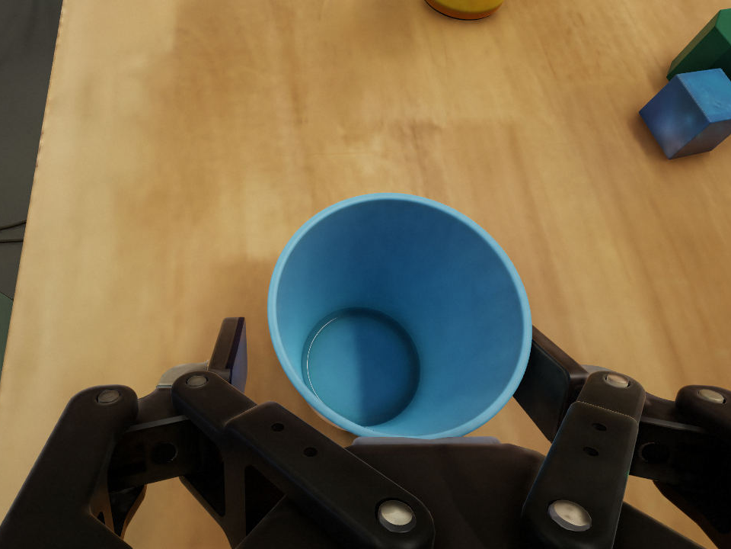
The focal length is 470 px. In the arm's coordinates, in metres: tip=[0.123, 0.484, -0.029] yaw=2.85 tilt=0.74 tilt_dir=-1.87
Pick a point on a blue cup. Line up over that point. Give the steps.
Blue cup: pixel (413, 306)
Spot straight below the gripper: (351, 357)
Error right in the picture ≈ 0.024 m
Error up in the picture ≈ 0.017 m
Picture right, in the arm's axes = (cos(yaw), sin(yaw)) = (cos(2.85), sin(2.85)) = (-0.958, 0.287)
Picture up, in the arm's axes = (-sin(yaw), cos(yaw)) = (-0.287, -0.958)
Move = error right · picture right + error up · picture up = 0.024 · (-0.958, 0.287) + 0.017 · (-0.287, -0.958) = (-0.028, -0.009) m
New position = tip + move = (0.123, 0.484) + (-0.028, -0.009) = (0.095, 0.475) m
Distance to move = √((-0.028)² + (-0.009)²) = 0.029 m
Lined up before moving (within 0.02 m)? 0.029 ≥ 0.02, so no
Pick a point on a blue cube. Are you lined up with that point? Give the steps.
Blue cube: pixel (695, 112)
Spot straight below the gripper: (351, 357)
Error right in the picture ≈ 0.186 m
Error up in the picture ≈ 0.127 m
Picture right, in the arm's axes = (cos(yaw), sin(yaw)) = (cos(2.85), sin(2.85)) = (-0.958, 0.287)
Picture up, in the arm's axes = (-sin(yaw), cos(yaw)) = (-0.287, -0.958)
Move = error right · picture right + error up · picture up = 0.186 · (-0.958, 0.287) + 0.127 · (-0.287, -0.958) = (-0.215, -0.068) m
New position = tip + move = (0.123, 0.484) + (-0.215, -0.068) = (-0.092, 0.416) m
Distance to move = √((-0.215)² + (-0.068)²) = 0.225 m
Lined up (within 0.02 m)? 0.225 ≥ 0.02, so no
